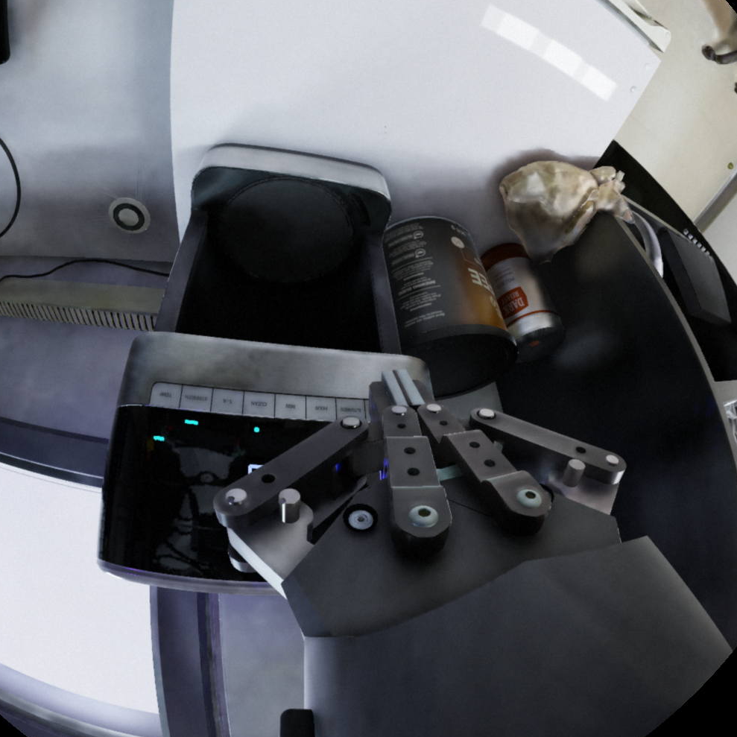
The crumpled brown bag located at column 534, row 208: nearer than 50 centimetres to the end effector's fingertips?
[A] No
[B] Yes

[B]

Say how far the tool tip is from the surface at column 439, row 384.
[A] 26 centimetres
[B] 40 centimetres

[A]

Which way should I jog the tool to line it up with the surface at column 557, row 264, left or right?
[A] right
[B] left

[A]

How much reach is still needed along the approach axis to get level with the surface at column 435, row 247?
[A] 23 centimetres
[B] 48 centimetres

[A]

Is the surface at column 435, row 247 located at the right of the gripper, in this picture?
[A] Yes
[B] No

[A]

